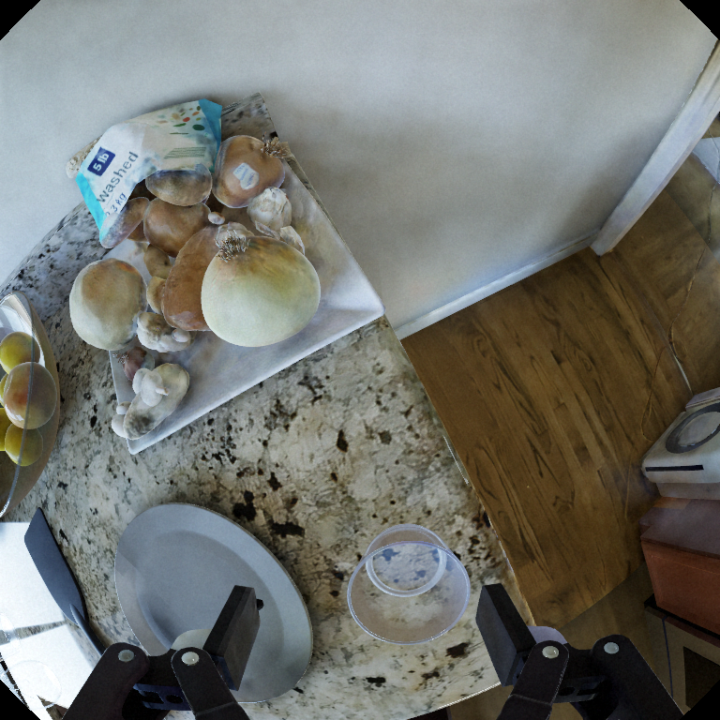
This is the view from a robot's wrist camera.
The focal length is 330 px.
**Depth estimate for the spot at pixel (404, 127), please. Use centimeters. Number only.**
41.4

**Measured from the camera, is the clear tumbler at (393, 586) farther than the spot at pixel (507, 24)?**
No.

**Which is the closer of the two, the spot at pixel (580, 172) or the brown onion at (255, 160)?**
brown onion at (255, 160)

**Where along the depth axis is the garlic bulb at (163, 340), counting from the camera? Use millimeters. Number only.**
262

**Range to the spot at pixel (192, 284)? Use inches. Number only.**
10.0

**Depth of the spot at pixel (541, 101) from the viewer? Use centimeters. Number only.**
42.2

